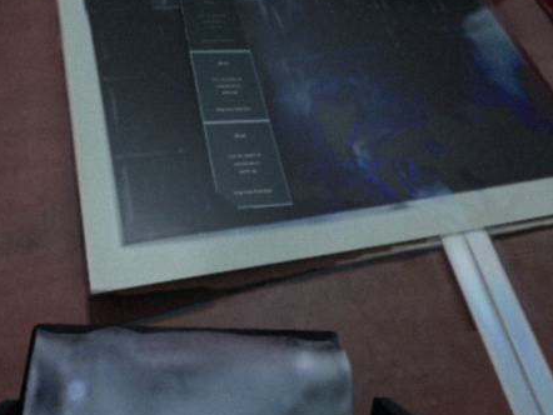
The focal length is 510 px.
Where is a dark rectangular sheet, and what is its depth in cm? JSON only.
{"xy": [392, 143], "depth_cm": 22.0}
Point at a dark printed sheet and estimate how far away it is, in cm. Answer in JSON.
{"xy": [244, 143], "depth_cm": 21.1}
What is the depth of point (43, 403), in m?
0.07
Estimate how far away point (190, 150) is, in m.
0.21
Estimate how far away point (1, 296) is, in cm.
18.3
